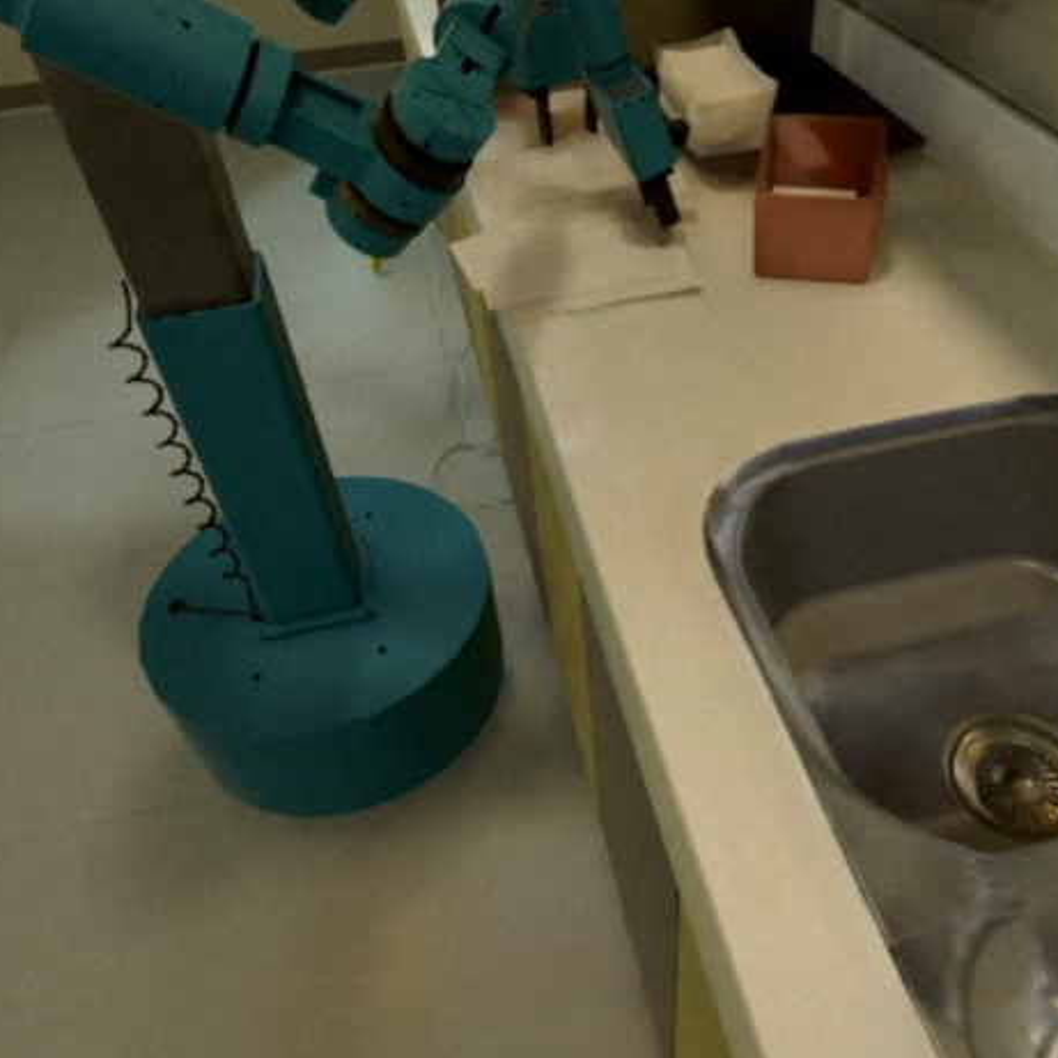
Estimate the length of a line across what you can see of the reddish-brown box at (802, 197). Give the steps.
Physical size ≈ 12.6 cm
Edge pixels: (755, 195), (885, 202)
Size in the image = √((885 − 755)² + (202 − 195)²) = 130 px
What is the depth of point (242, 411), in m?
1.190
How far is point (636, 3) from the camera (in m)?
1.370
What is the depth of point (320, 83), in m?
0.691
